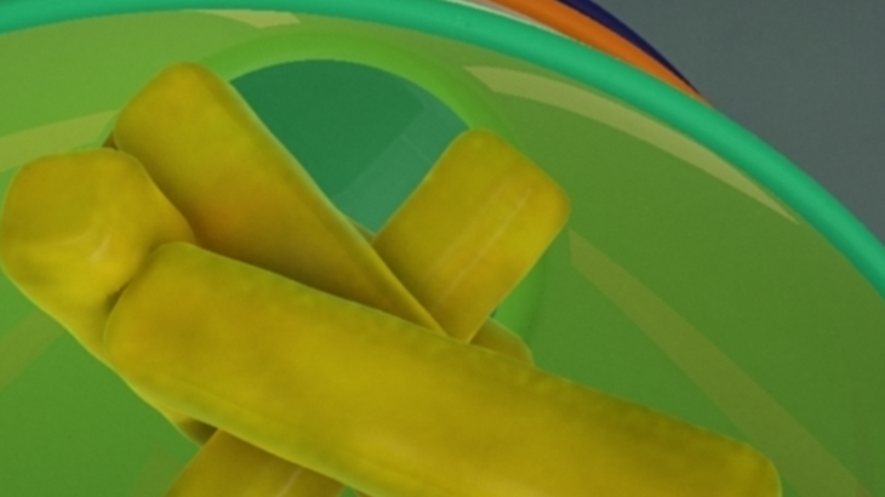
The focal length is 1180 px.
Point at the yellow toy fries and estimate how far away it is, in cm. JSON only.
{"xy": [63, 255], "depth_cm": 8.8}
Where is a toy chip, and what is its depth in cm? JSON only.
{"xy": [352, 413], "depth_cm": 8.0}
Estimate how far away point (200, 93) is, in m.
0.105
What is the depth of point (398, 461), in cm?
7.8
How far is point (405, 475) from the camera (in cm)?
7.8
